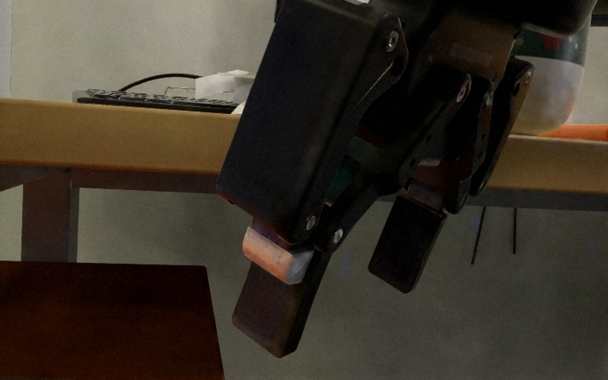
- What distance is there between point (489, 214) and the black cables at (127, 88)? Use centimetres. Answer in JSON.
- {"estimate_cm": 70.7}
- which one is more distant point (138, 87) or the black cables at (127, 88)
Answer in JSON.
- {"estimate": "point (138, 87)"}
- Please estimate how far point (80, 68) lies from point (495, 76). Use centimetres. Answer in JSON.
- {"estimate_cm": 94.1}
- Check whether the distance from the camera to point (89, 230) is below 70 cm. Answer in JSON.
- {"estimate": false}
- How far off is point (89, 230) from point (138, 87)? Use centimetres. Answer in JSON.
- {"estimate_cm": 25.7}
- Tell me the distance from the viewpoint to point (226, 2). Use centimetres. Answer in JSON.
- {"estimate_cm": 107.4}
- How much farther into the scene does point (489, 214) lie than point (552, 129)? Use centimetres. Answer in JSON.
- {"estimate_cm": 81.3}
- Depth estimate for point (80, 68), please. Use centimetres. Answer in JSON.
- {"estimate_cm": 103.8}
